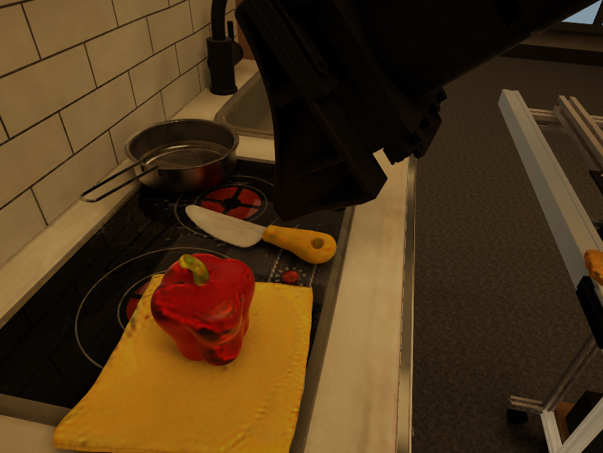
Camera distance of the silver pot @ (x=192, y=152)? Use a full sentence. In this image, the depth of the silver pot @ (x=192, y=152) is roughly 43 cm.
Which is closer: the red bell pepper @ (x=189, y=303), the knife @ (x=322, y=252)? Use a full sentence. Weighing the red bell pepper @ (x=189, y=303) against the knife @ (x=322, y=252) for camera distance, the nearer is the red bell pepper.
camera to the point at (x=369, y=105) distance pls
Use a full sentence. Along the camera's viewing axis, the point at (x=369, y=105) is 19 cm out.
How much distance separates the camera from the point at (x=137, y=59)? Use a full sentence. The z-distance from the camera to the point at (x=137, y=59) is 42 cm.
From this vantage point, how far off is the point at (x=490, y=267)? Use a full sentence. The distance between the lens and the point at (x=490, y=267) is 131 cm.
What is the depth value of the point at (x=454, y=381)? Use a full sentence. The estimated depth of the point at (x=454, y=381) from the camera is 99 cm.
Can you see whether the point at (x=458, y=347) or the point at (x=329, y=381) is farther from the camera? Use a full sentence. Of the pair the point at (x=458, y=347) and the point at (x=329, y=381), the one farther out is the point at (x=458, y=347).
Is the separation between the point at (x=56, y=318) and the camera under 50 cm? Answer yes or no. Yes
